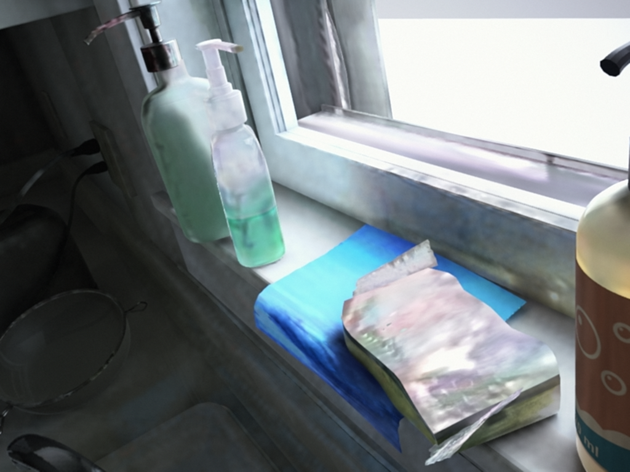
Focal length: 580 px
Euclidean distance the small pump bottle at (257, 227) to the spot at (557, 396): 0.249 m
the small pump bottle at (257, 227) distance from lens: 0.444 m
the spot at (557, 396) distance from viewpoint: 0.268 m
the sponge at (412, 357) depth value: 0.296 m
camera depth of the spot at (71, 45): 0.868 m
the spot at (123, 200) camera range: 1.097 m
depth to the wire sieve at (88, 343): 0.859 m
